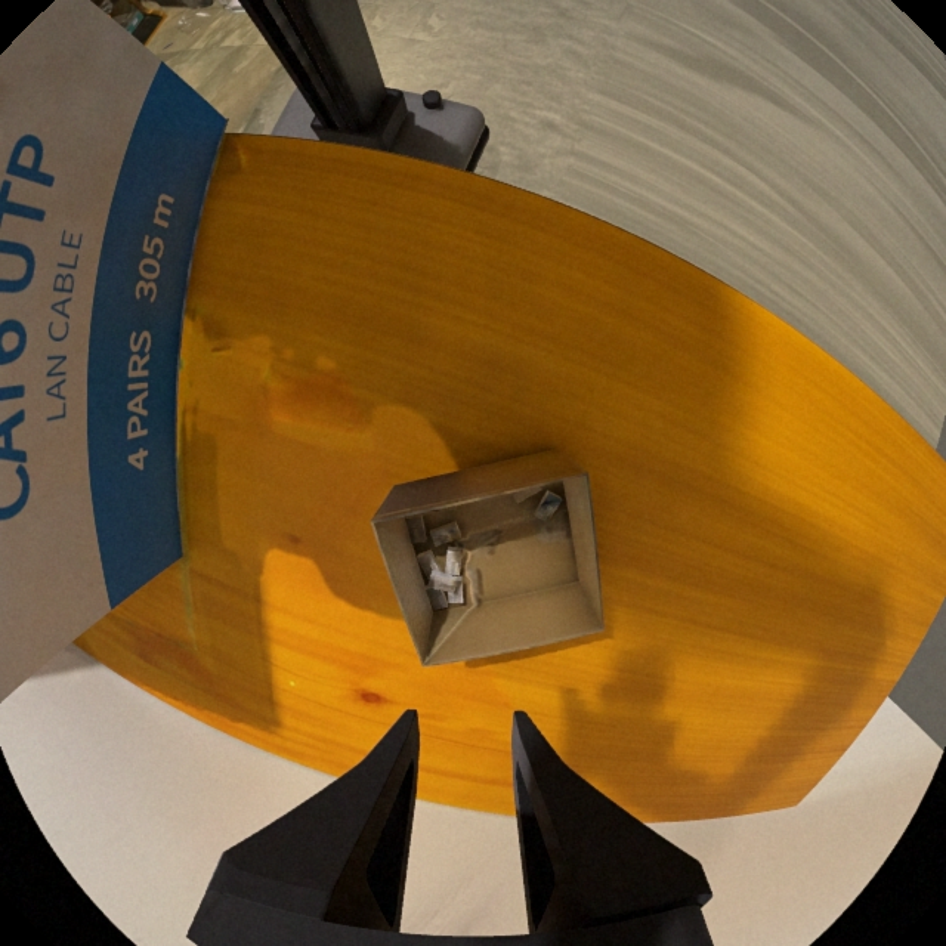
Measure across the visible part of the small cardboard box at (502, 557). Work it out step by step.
Physical size ≈ 13.4 cm
Endpoints: (391, 582), (595, 537)
Size in the image = √((595 − 391)² + (582 − 537)²) = 209 px
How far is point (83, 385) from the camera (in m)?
0.197
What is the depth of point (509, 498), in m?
0.328
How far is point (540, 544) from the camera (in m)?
0.337
